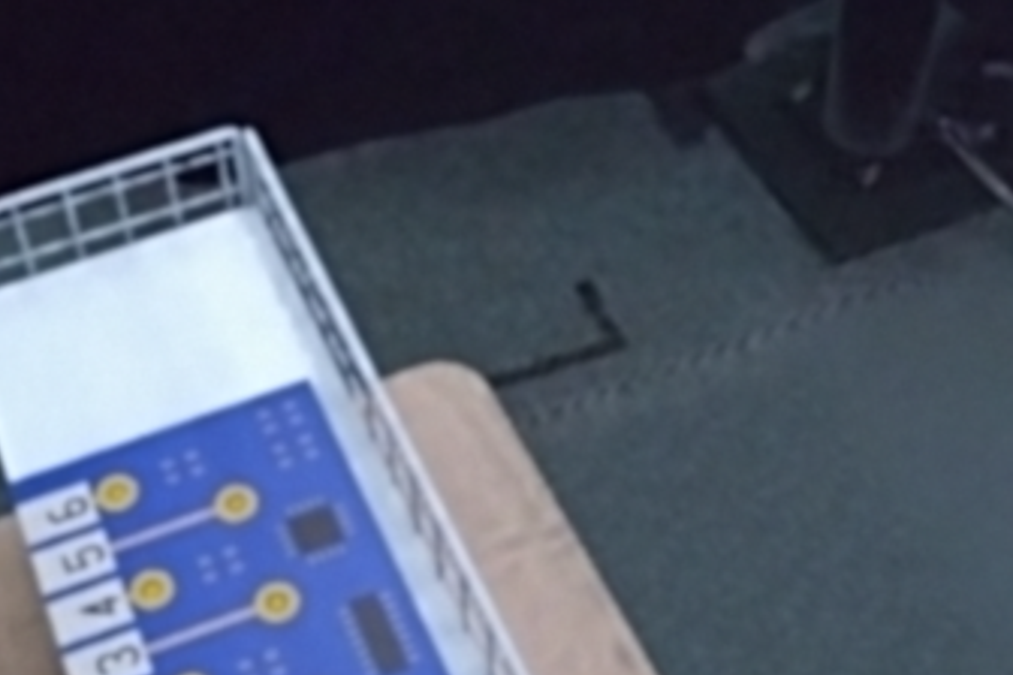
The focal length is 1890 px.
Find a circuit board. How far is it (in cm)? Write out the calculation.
Position in the image: (182, 619)
Endpoints: (66, 670), (388, 546)
Size in pixels = √((388 - 66)² + (670 - 546)²) = 345 px
True size ≈ 13.8 cm
Depth = focal length × true size / size in pixels = 1890 × 13.8 / 345 = 75.6 cm
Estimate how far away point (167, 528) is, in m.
0.785
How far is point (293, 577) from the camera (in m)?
0.762
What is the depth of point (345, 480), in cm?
79.1
